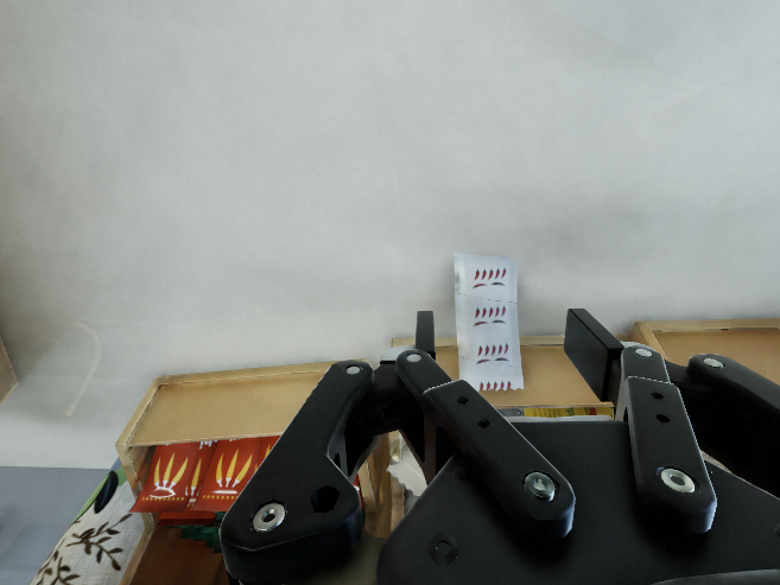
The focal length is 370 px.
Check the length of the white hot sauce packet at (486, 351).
Roughly 80 mm.
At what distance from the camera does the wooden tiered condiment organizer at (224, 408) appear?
Roughly 255 mm.
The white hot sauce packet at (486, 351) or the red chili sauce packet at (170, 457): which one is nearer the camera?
The white hot sauce packet.
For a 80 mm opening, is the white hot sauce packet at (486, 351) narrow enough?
Yep.
